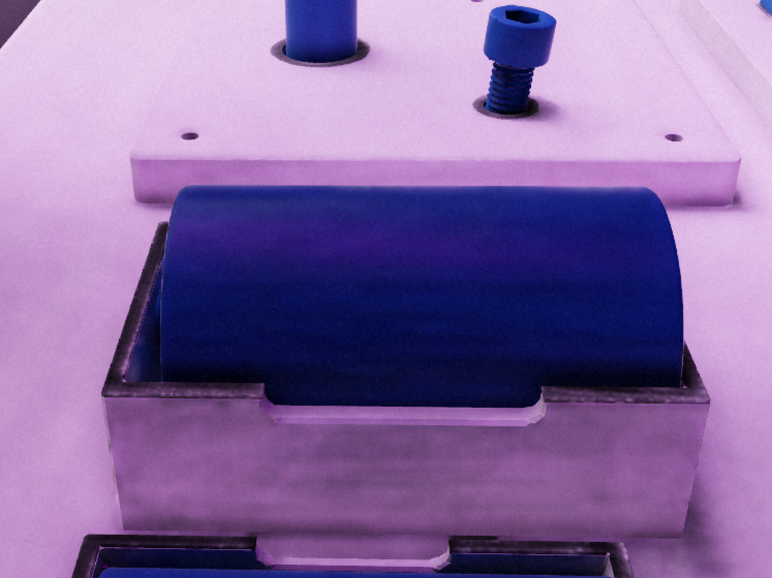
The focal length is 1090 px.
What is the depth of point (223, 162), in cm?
19.5
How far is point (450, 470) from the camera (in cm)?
12.2
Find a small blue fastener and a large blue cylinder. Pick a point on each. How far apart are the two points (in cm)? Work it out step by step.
Small blue fastener: at (517, 56), depth ~ 20.2 cm
Large blue cylinder: at (303, 283), depth ~ 12.0 cm
Offset in the image plane ~ 5.5 cm
Depth offset = 20.2 - 12.0 = 8.2 cm
Distance = sqrt(offset in the image plane**2 + depth offset**2) = sqrt(5.5**2 + 8.2**2) = 9.9 cm
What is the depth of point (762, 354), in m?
0.157
